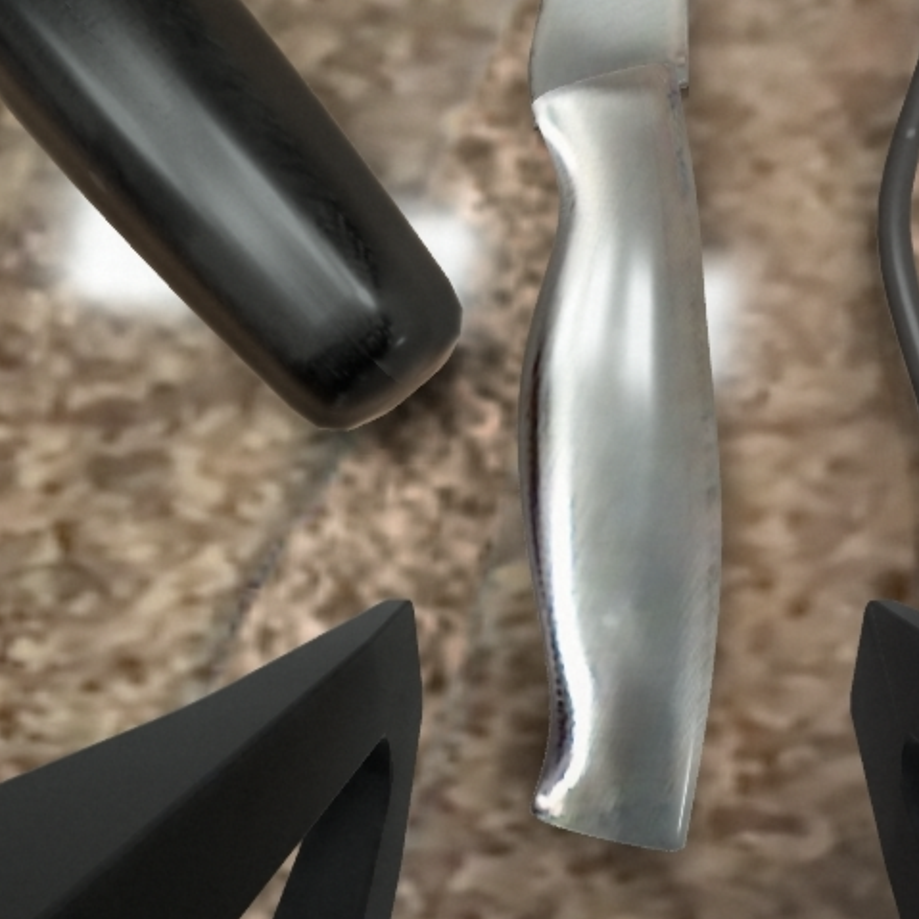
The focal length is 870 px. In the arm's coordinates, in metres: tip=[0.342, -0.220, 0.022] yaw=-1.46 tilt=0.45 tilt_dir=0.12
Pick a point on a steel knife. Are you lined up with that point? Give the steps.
Steel knife: at (639, 359)
Where the gripper would land: (627, 613)
Offset right in the image ~ 0.001 m
Offset up in the image ~ 0.035 m
Image right, in the arm's axes = (cos(yaw), sin(yaw)) = (cos(-1.46), sin(-1.46)) = (0.111, -0.994)
Image up, in the arm's axes = (-sin(yaw), cos(yaw)) = (0.994, 0.111)
Move = offset right * image right + offset up * image up = 0.001 * (0.111, -0.994) + 0.035 * (0.994, 0.111) = (0.035, 0.003) m
Goal = tip + move = (0.342, -0.220) + (0.035, 0.003) = (0.377, -0.217) m
Length of the move = sqrt(0.035**2 + 0.003**2) = 0.035 m
Lined up (within 0.02 m)? 0.035 >= 0.02, so no
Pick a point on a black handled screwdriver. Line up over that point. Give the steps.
Black handled screwdriver: at (284, 286)
Where the gripper would land: (627, 613)
Offset right in the image ~ -0.041 m
Offset up in the image ~ 0.041 m
Image right, in the arm's axes = (cos(yaw), sin(yaw)) = (cos(-1.46), sin(-1.46)) = (0.111, -0.994)
Image up, in the arm's axes = (-sin(yaw), cos(yaw)) = (0.994, 0.111)
Move = offset right * image right + offset up * image up = -0.041 * (0.111, -0.994) + 0.041 * (0.994, 0.111) = (0.036, 0.045) m
Goal = tip + move = (0.342, -0.220) + (0.036, 0.045) = (0.378, -0.175) m
Length of the move = sqrt(0.036**2 + 0.045**2) = 0.058 m
Lined up before the move (within 0.02 m)? 0.058 >= 0.02, so no
